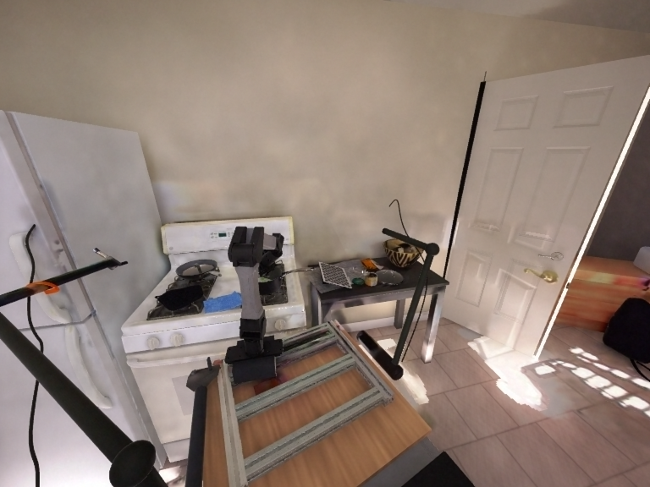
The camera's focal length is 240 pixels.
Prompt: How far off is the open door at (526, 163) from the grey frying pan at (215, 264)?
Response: It's about 217 centimetres.

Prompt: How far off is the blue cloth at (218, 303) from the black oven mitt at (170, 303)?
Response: It's about 20 centimetres.

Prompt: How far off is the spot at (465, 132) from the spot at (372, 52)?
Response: It's about 90 centimetres.

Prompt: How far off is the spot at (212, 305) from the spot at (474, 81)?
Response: It's about 222 centimetres.

